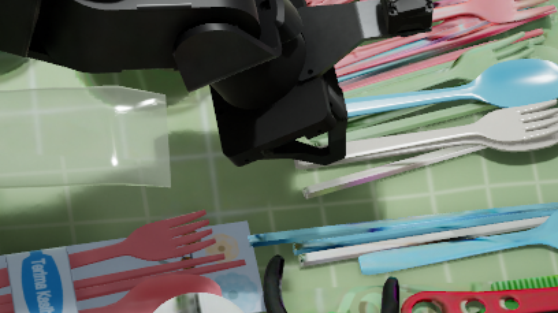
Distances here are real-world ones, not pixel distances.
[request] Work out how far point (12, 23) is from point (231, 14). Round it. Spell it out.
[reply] twelve centimetres
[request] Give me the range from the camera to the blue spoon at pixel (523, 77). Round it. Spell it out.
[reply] one hundred seventy-three centimetres
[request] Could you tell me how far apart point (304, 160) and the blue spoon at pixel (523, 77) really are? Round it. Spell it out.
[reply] sixteen centimetres
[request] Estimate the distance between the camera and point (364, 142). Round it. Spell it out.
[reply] one hundred seventy centimetres
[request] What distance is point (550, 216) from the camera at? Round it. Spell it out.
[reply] one hundred sixty-eight centimetres
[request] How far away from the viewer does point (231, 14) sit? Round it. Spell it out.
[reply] one hundred fifty centimetres
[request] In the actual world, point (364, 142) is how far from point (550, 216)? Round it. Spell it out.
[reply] twelve centimetres
